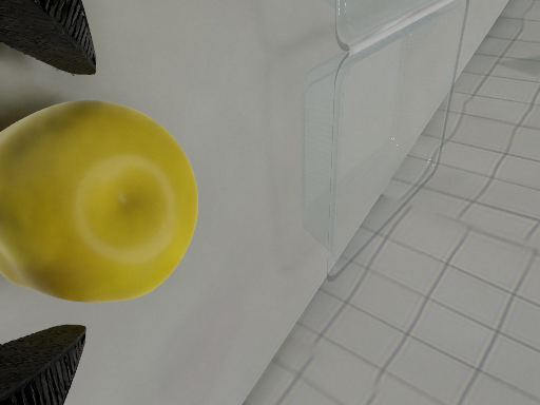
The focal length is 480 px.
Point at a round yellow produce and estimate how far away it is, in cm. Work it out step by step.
Location: (78, 224)
Edge pixels: (99, 100), (99, 302)
Size in the image = 302 - 100 = 202 px
Real size ≈ 6.9 cm
Depth = focal length × real size / size in the image = 480 × 6.9 / 202 = 16.4 cm
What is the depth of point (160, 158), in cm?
16.9
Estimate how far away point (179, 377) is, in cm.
33.9
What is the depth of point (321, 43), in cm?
35.5
